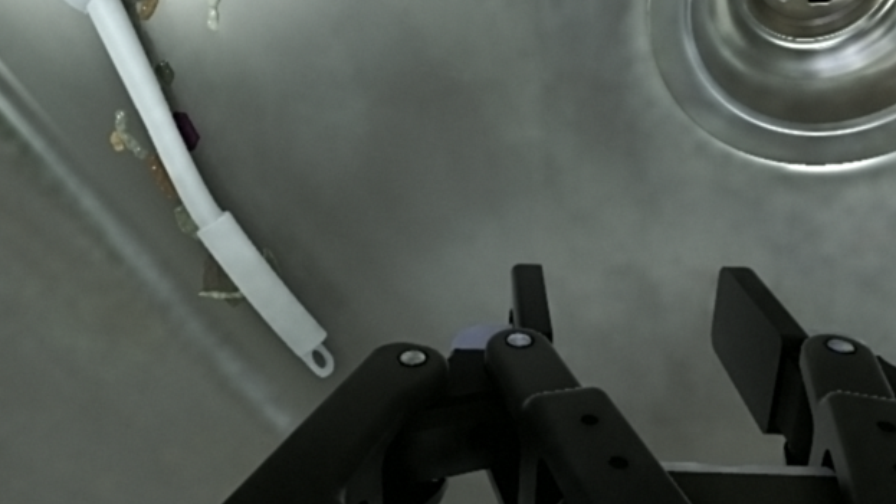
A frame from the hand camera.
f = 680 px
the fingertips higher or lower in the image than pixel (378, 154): lower
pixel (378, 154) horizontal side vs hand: left
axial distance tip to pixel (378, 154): 0.114 m
